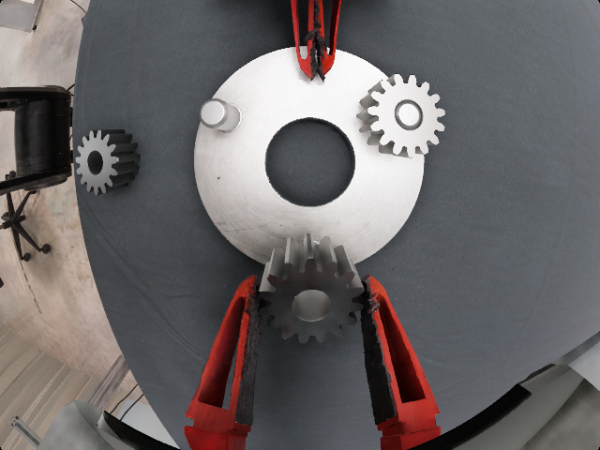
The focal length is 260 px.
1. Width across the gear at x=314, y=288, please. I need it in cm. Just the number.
4.0
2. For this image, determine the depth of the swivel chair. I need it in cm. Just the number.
111.7
